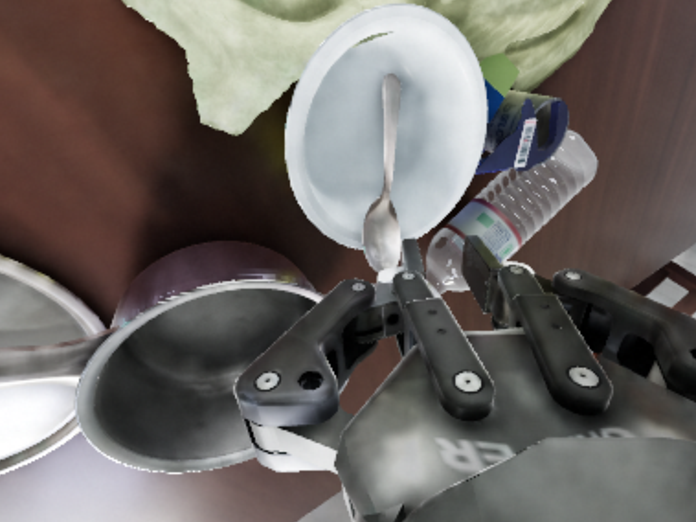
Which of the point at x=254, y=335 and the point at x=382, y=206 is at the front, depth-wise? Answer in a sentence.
The nearer one is the point at x=382, y=206.

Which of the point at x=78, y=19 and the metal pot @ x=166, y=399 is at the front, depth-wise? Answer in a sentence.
The nearer one is the point at x=78, y=19.

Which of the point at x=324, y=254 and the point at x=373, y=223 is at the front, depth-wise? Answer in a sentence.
The nearer one is the point at x=373, y=223.

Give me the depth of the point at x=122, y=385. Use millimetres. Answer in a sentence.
The depth is 234 mm.

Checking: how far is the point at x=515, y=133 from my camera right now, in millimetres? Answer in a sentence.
I'd say 238 mm.

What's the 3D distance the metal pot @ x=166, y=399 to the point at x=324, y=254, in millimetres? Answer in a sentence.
They're about 157 mm apart.

